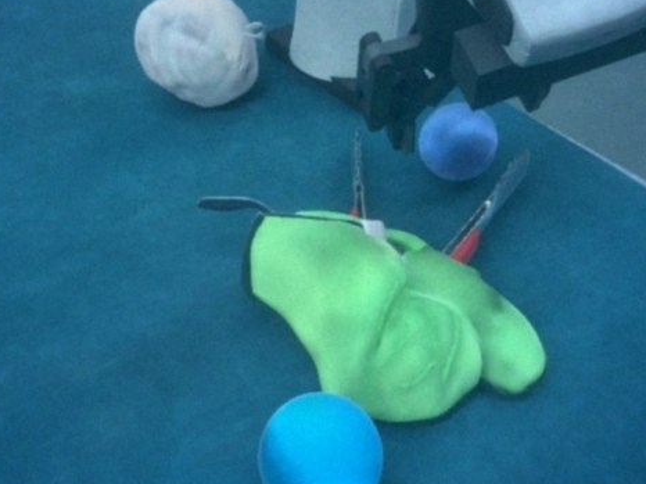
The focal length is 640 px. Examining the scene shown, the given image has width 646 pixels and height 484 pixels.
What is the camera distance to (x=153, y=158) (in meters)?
0.571

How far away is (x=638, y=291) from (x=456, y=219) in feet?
0.442

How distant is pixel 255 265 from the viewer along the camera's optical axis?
0.410 meters

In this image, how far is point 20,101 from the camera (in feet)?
2.144

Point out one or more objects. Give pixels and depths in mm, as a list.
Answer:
- blue ball (326, 434): 299 mm
- purple ball (454, 128): 489 mm

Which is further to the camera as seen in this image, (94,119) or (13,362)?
(94,119)

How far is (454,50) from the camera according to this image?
0.937ft

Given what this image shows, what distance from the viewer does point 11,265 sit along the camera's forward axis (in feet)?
1.576

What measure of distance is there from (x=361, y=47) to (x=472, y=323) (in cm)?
17.1

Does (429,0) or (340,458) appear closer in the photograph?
(340,458)

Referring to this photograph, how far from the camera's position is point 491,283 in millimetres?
446

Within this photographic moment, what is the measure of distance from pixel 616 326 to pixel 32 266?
0.411 metres

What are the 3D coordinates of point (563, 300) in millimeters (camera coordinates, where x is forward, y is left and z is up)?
(433, -161, -39)

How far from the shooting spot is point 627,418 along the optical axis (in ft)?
1.205

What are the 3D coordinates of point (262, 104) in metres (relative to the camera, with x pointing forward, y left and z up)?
(0.629, 0.059, 0.133)

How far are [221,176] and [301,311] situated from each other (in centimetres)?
20.6

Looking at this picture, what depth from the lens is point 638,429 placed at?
1.188ft

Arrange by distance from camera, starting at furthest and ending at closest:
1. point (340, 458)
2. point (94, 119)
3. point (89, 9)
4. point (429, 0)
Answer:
point (89, 9)
point (94, 119)
point (429, 0)
point (340, 458)
